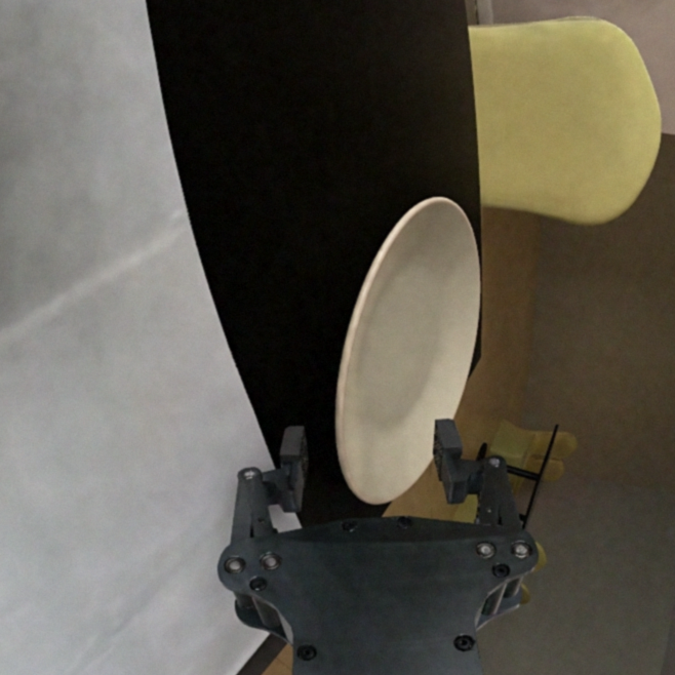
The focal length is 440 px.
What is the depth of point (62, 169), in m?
0.086
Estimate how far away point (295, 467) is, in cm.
15.3
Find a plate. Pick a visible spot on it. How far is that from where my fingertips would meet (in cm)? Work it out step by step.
Where the fingertips would meet: pixel (370, 445), depth ~ 17.2 cm
Plate: pixel (418, 266), depth ~ 25.0 cm
Ahead = object depth - fingertip depth = 25.0 - 17.2 = 7.8 cm
Right of the fingertips ~ 2.8 cm
Down from the fingertips ~ -7.8 cm
Straight-line distance = sqrt(ahead**2 + right**2 + down**2) = sqrt(7.8**2 + 2.8**2 + (-7.8)**2) = 11.4 cm
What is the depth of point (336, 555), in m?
0.109
